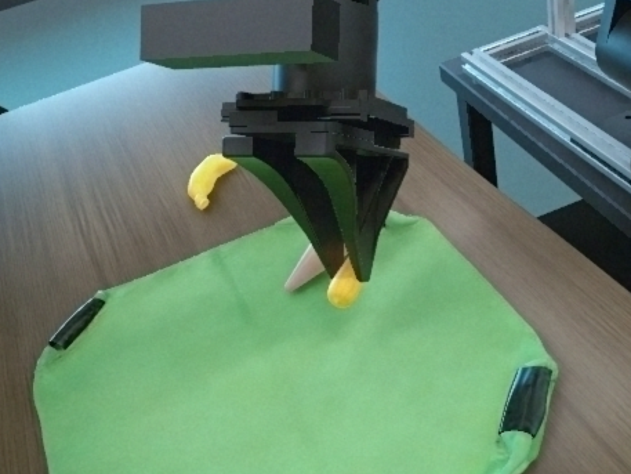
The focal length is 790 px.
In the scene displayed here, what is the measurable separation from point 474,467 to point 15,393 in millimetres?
305

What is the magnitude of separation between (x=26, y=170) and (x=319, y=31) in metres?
0.522

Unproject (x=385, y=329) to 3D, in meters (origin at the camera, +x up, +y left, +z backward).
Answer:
(-0.058, -0.044, -0.489)

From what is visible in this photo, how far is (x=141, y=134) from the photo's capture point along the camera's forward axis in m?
0.783

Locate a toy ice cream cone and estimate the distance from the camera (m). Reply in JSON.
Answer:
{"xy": [309, 268], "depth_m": 0.534}

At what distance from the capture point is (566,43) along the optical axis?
2.539 ft

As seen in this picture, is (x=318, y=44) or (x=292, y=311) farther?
(x=292, y=311)

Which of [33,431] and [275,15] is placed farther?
[33,431]

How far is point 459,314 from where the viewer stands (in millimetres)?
485

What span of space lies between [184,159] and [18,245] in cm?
15.9

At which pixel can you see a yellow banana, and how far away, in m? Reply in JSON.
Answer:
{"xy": [195, 190], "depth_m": 0.646}

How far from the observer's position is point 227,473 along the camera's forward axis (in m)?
0.429

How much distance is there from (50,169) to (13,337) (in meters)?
0.241

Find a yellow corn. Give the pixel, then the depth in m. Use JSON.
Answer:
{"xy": [340, 285], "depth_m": 0.463}

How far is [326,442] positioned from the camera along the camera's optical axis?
1.409ft

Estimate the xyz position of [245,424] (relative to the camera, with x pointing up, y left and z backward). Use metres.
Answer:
(-0.108, 0.040, -0.454)

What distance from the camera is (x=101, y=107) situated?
0.856 m

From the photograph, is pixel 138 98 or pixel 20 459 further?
pixel 138 98

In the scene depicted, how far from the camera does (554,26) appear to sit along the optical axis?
2.598 ft

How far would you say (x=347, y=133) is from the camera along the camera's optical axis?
0.391 m
